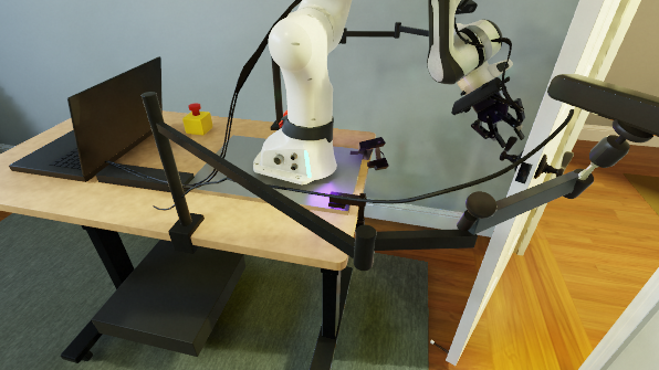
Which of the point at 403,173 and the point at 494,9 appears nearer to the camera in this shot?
the point at 494,9

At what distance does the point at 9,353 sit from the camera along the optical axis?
1385mm

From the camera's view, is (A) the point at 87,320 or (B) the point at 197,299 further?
(A) the point at 87,320

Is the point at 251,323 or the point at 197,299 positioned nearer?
the point at 197,299

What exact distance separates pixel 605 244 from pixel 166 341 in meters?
2.213

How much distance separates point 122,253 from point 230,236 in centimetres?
92.0

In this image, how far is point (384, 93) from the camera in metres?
1.672

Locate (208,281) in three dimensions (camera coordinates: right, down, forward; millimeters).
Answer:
(-500, 396, 1441)

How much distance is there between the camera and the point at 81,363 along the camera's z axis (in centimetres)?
135.9

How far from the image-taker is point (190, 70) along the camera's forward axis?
1.835 meters

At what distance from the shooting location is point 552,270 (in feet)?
5.897

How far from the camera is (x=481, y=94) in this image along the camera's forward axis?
87.7cm

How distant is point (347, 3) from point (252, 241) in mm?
534

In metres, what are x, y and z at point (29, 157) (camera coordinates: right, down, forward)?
(-0.865, -0.080, 0.992)

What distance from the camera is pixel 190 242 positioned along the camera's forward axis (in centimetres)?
77.0

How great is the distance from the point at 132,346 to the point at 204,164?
93.8cm

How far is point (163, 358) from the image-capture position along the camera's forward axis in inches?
54.46
